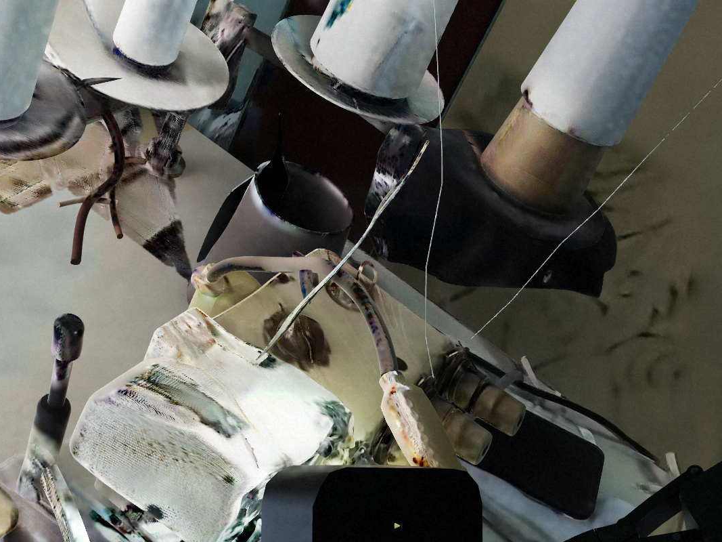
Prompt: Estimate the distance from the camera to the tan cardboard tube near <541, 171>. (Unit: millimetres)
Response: 790

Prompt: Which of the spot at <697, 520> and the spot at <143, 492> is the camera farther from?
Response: spot at <697, 520>

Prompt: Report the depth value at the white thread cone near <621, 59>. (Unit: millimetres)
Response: 749

